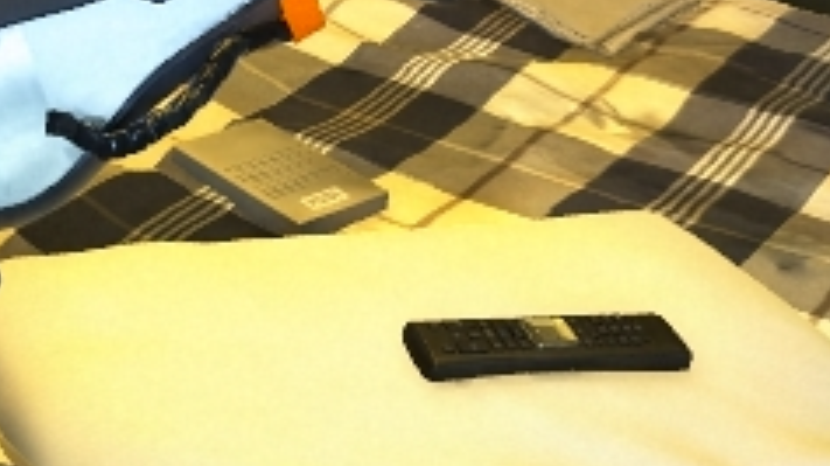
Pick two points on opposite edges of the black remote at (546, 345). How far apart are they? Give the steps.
Physical size: about 19.3 cm
Endpoints: (406, 351), (682, 341)
Size in pixels = sqrt((682 - 406)^2 + (351 - 341)^2) = 276 px
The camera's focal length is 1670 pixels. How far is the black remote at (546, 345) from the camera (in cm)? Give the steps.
Depth = focal length * physical size / size in pixels = 1670 * 19.3 / 276 = 116.8 cm
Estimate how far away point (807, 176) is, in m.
1.49
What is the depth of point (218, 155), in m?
1.48
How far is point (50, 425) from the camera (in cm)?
103.5
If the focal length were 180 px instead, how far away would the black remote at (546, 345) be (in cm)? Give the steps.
Depth = focal length * physical size / size in pixels = 180 * 19.3 / 276 = 12.6 cm
